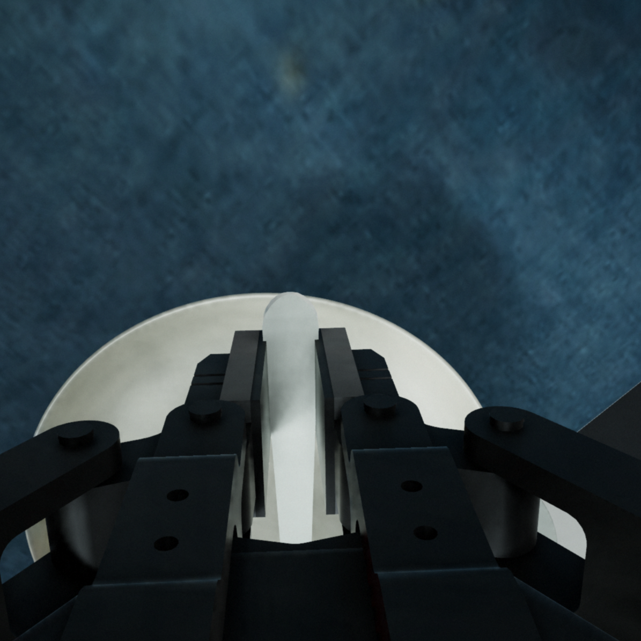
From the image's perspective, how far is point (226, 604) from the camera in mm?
78

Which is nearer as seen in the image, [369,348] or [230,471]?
[230,471]

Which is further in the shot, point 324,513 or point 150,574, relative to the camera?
point 324,513

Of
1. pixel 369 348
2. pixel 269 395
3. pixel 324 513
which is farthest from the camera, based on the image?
pixel 324 513

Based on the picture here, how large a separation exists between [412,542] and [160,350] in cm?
14.5

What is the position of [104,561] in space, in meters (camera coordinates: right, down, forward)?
(-0.021, 0.024, 0.075)

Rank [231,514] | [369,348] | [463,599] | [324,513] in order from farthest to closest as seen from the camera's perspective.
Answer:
[324,513] → [369,348] → [231,514] → [463,599]

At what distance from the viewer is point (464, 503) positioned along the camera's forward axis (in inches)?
3.29

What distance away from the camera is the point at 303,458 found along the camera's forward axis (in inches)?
6.39

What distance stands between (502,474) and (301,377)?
2.20 inches

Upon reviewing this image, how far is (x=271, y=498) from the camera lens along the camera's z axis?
0.233 m

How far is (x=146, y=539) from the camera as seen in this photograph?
78 millimetres

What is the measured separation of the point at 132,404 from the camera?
0.219 m

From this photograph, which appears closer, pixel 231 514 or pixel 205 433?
pixel 231 514

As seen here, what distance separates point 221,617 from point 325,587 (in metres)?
0.013

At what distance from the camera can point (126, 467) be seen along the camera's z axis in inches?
4.40

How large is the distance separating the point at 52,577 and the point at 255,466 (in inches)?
1.38

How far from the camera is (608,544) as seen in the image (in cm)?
9.4

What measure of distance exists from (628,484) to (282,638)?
0.049m

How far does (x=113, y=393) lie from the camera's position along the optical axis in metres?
0.216

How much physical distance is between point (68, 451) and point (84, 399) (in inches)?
4.36

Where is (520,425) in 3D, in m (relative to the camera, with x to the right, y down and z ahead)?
(0.029, 0.015, 0.110)

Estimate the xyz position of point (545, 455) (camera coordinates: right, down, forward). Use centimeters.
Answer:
(3.0, 1.8, 10.3)
